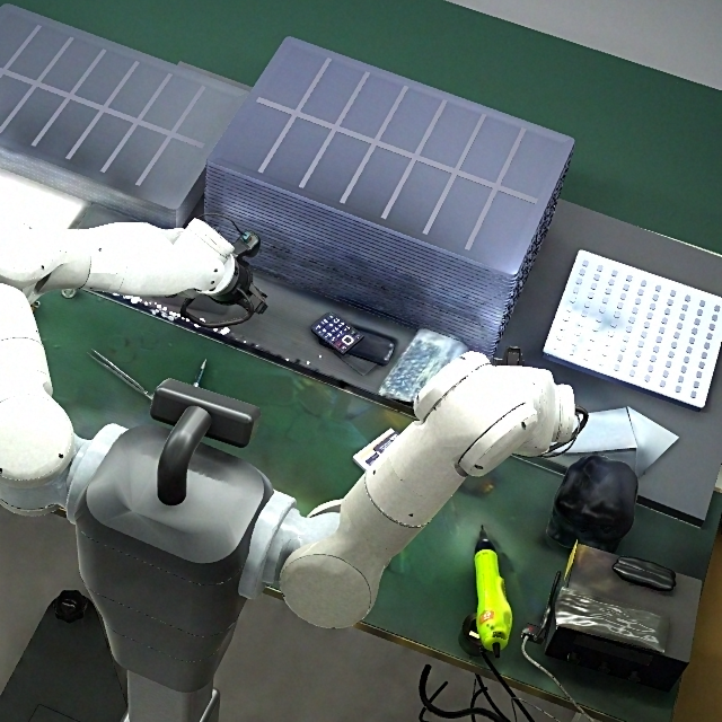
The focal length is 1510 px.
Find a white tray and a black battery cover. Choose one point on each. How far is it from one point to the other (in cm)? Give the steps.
White tray: pixel (593, 355), depth ≈ 248.8 cm
Black battery cover: pixel (379, 348), depth ≈ 246.4 cm
Gap in the image plane ≈ 35.3 cm
Depth gap = 248.8 - 246.4 = 2.4 cm
Total distance = sqrt(gap in the image plane^2 + depth gap^2) = sqrt(35.3^2 + 2.4^2) = 35.4 cm
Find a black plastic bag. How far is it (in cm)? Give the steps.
Location: (598, 494)
Opposite edges: (555, 494), (635, 514)
Size in pixels = sqrt((635 - 555)^2 + (514 - 494)^2) = 82 px
Real size ≈ 12.2 cm
Depth = focal length * real size / size in pixels = 1510 * 12.2 / 82 = 224.7 cm
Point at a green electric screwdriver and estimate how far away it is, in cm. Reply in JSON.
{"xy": [489, 592], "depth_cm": 217.8}
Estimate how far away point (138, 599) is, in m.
1.825
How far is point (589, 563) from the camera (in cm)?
219.4
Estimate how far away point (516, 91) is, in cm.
289.7
